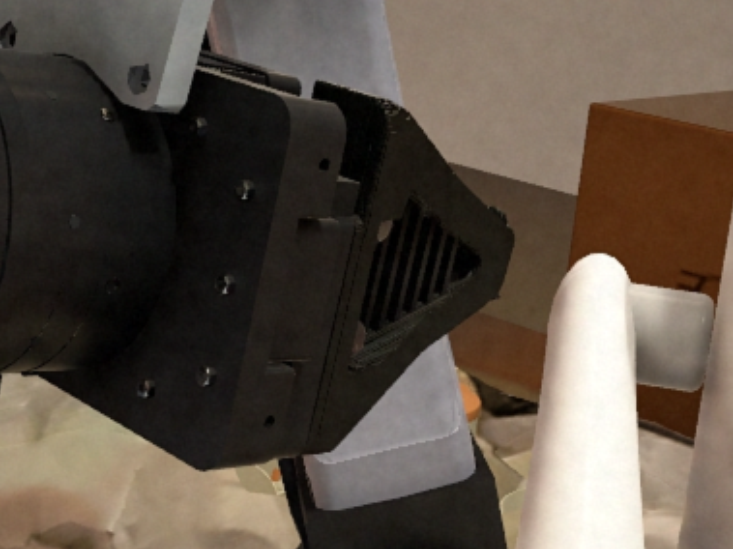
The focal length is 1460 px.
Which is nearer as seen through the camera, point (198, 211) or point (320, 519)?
point (198, 211)

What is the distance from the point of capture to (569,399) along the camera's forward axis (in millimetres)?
194

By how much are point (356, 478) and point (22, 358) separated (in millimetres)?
226

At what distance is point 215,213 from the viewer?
0.24 m

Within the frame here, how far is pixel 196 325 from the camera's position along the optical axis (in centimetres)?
24.8

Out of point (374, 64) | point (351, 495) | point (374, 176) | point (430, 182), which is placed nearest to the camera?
point (374, 176)

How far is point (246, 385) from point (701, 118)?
1.42 meters

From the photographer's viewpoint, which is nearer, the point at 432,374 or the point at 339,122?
the point at 339,122

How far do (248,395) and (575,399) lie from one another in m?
0.07

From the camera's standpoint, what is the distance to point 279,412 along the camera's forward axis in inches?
9.84

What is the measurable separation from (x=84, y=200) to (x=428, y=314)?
0.293 ft

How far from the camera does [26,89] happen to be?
0.781ft

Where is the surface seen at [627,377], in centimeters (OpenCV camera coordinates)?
(3.7, 1.4, 20.4)

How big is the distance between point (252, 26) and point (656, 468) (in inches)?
26.19

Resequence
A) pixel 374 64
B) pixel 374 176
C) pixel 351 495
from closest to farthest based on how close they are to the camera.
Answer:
1. pixel 374 176
2. pixel 374 64
3. pixel 351 495

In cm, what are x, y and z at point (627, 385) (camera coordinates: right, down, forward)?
(3.6, 1.5, 20.2)

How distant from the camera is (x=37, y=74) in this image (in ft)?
0.80

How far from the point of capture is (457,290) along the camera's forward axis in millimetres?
310

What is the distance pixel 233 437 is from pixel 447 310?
0.08 metres

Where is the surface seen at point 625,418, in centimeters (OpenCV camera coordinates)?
(3.4, 1.9, 19.3)

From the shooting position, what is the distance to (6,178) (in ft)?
0.75

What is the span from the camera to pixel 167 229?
0.25 metres

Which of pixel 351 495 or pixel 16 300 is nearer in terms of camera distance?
pixel 16 300
